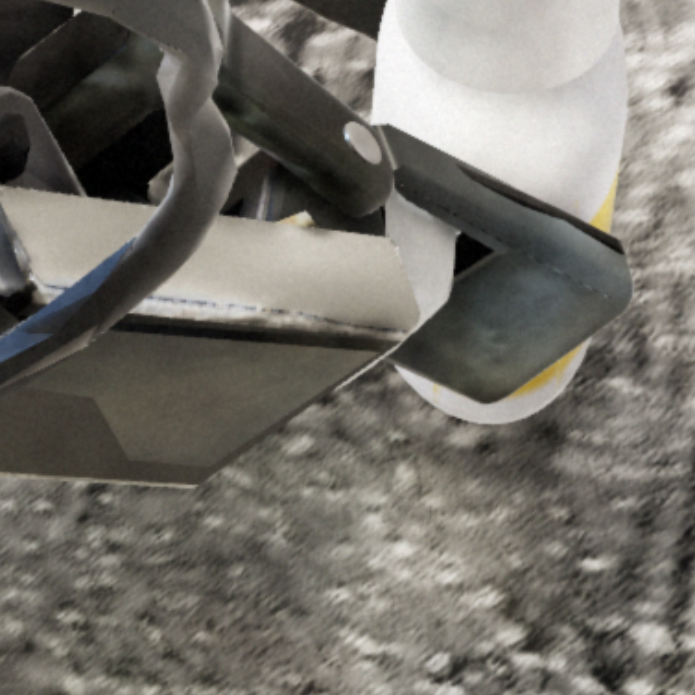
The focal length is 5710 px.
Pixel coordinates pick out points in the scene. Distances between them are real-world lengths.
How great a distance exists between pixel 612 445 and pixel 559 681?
0.104 feet

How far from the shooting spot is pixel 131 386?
51.9 centimetres

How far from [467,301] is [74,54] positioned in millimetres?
55

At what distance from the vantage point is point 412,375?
0.607 m

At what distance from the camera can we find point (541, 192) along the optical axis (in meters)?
0.578

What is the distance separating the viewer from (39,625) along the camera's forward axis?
0.600 m

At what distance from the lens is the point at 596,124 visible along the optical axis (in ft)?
1.907

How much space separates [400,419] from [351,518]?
0.015 metres

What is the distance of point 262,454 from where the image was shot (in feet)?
2.017

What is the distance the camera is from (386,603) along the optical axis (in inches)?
23.77

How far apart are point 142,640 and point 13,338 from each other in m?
0.117

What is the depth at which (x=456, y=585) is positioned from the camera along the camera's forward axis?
1.987 ft

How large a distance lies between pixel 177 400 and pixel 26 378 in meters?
0.041

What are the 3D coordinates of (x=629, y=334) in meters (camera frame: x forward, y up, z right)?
(0.628, 0.001, 0.031)

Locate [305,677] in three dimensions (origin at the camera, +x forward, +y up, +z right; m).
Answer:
(0.597, -0.035, -0.004)

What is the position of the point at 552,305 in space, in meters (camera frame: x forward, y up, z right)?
(0.577, 0.004, 0.021)

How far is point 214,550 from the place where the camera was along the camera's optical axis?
60.7cm
